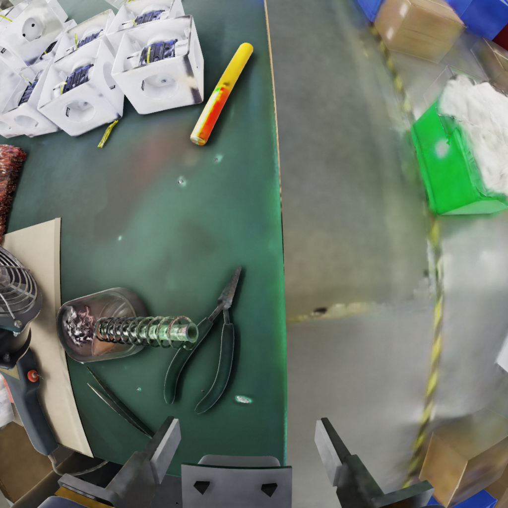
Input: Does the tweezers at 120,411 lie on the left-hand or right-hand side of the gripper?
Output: left
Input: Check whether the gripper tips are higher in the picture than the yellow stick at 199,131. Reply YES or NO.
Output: NO
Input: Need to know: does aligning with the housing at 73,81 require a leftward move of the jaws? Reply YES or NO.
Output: YES
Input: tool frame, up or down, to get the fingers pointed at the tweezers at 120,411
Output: down
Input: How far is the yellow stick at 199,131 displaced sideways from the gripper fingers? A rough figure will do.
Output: left 2 in
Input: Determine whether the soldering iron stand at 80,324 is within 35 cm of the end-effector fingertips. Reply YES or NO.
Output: YES
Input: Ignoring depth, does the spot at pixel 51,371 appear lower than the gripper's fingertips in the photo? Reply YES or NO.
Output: NO
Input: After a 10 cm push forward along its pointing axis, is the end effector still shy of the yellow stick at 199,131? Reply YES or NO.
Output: NO
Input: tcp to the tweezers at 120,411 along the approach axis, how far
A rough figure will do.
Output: ~3 in
